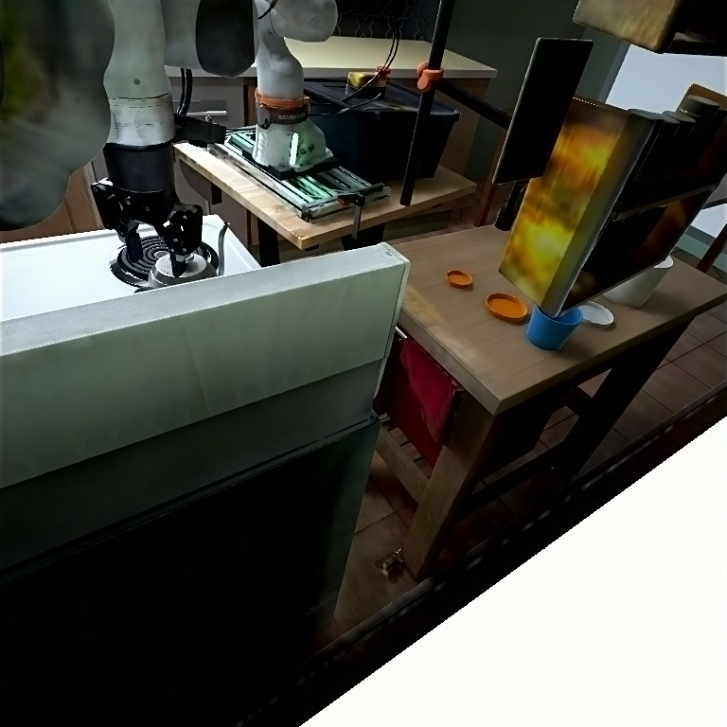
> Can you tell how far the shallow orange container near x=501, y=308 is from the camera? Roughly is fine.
That's 41in.
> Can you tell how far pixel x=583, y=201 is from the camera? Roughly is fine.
That's 22in.
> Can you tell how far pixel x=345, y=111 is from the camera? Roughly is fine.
That's 49in.
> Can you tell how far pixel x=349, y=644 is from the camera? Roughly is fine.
That's 49in.
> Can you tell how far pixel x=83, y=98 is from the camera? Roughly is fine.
That's 10in.
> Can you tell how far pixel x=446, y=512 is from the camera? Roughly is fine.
That's 46in.
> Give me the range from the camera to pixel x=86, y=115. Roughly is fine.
Roughly 10in.
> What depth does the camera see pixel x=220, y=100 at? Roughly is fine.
Pixel x=220, y=100 sits about 76in away.
